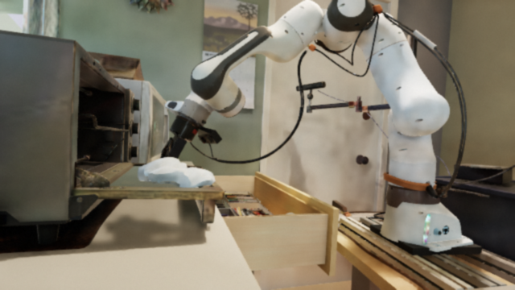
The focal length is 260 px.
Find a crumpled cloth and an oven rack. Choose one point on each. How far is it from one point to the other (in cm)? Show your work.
Crumpled cloth: at (187, 176), depth ≈ 40.1 cm
Oven rack: at (103, 128), depth ≈ 38.8 cm
Difference across the image ≈ 14.1 cm
Depth difference = 40.1 − 38.8 = 1.3 cm
Straight-line distance = √(difference across the image² + depth difference²) = √(14.1² + 1.3²) = 14.2 cm
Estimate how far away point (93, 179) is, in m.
0.337
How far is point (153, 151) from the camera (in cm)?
88.5
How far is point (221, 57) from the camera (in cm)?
67.3
